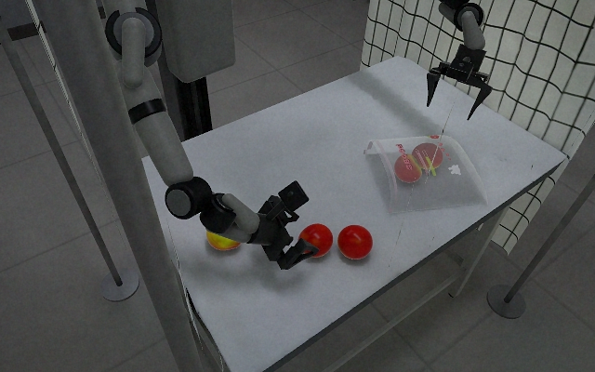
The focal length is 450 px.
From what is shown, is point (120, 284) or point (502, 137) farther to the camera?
point (120, 284)

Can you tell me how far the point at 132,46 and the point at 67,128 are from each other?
1.851 m

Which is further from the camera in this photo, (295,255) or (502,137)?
(502,137)

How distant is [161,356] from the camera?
151.7 cm

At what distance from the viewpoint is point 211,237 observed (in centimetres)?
89.8

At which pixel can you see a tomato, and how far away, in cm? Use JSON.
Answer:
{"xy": [357, 242], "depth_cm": 89.2}

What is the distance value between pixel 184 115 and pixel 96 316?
0.818m

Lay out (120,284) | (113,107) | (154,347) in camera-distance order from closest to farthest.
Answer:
(113,107), (154,347), (120,284)

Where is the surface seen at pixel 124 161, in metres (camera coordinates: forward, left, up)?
(0.233, 0.090, 0.013)

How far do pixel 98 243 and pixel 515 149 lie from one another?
1.304m

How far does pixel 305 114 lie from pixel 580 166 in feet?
5.645

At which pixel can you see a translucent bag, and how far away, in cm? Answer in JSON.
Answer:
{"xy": [412, 152], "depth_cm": 104.5}

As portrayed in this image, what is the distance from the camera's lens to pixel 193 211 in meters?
0.748

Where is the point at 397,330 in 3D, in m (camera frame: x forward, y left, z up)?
(1.614, -0.359, -0.519)

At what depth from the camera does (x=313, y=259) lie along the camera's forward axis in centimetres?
92.6

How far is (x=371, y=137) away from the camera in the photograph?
3.944 feet

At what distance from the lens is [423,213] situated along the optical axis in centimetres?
102.2

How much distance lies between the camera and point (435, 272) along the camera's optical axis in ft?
5.869

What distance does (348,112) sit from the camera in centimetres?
127.5
